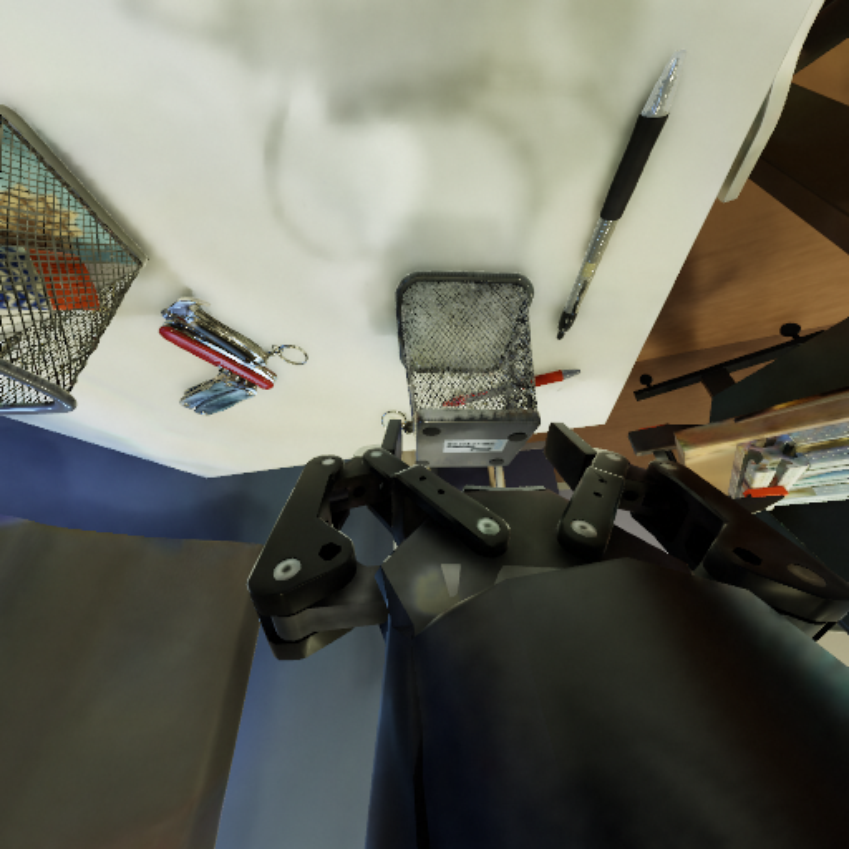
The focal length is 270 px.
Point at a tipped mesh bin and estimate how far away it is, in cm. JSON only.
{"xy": [499, 428], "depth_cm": 14.7}
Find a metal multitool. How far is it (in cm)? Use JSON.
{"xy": [214, 388], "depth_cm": 27.1}
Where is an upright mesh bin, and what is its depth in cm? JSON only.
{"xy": [40, 383], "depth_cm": 11.5}
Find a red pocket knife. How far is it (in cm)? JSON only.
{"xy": [179, 325], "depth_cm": 21.1}
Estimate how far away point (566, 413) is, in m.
0.341
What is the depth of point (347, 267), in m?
0.180
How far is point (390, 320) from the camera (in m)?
0.218
